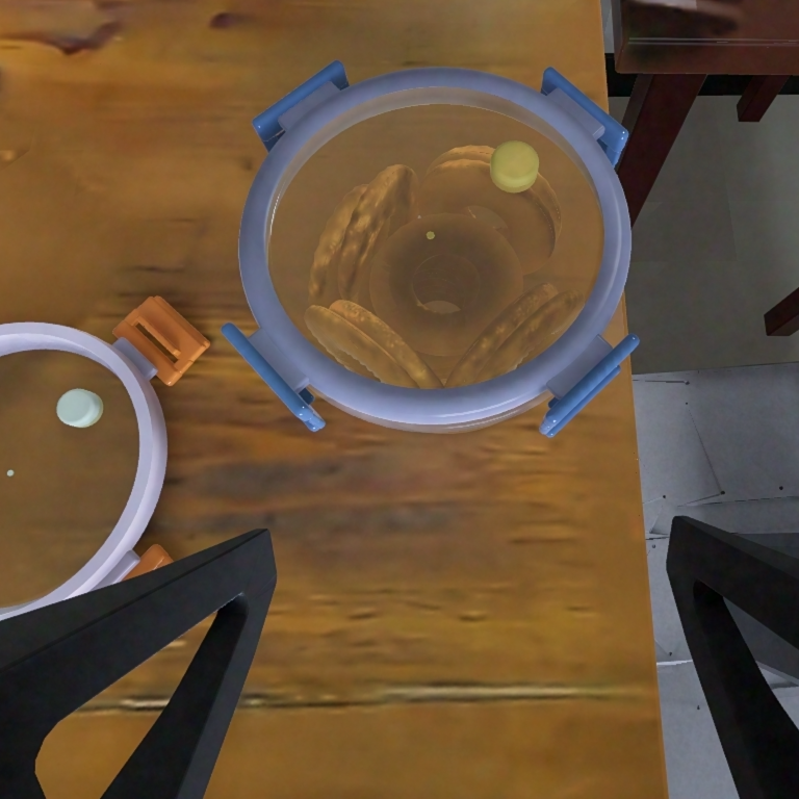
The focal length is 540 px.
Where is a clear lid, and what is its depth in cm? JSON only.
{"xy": [379, 216], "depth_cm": 16.4}
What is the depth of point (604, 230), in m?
0.161
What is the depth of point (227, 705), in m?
0.099
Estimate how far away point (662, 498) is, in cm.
59.2
